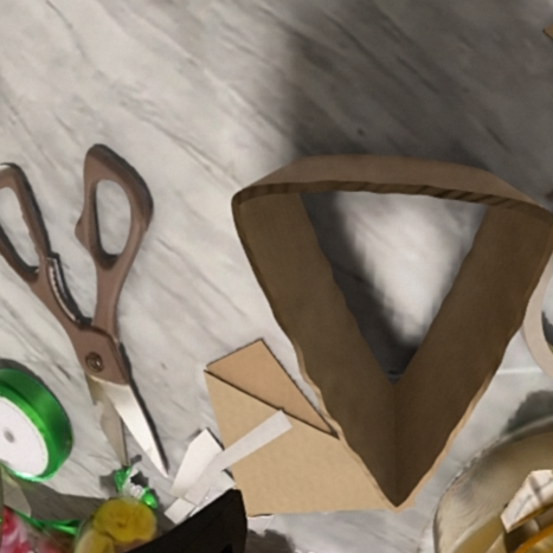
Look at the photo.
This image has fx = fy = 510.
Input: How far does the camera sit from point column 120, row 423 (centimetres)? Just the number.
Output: 30.1
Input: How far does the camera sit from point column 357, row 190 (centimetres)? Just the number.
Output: 13.9
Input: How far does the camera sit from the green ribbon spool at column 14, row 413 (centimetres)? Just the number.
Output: 29.2
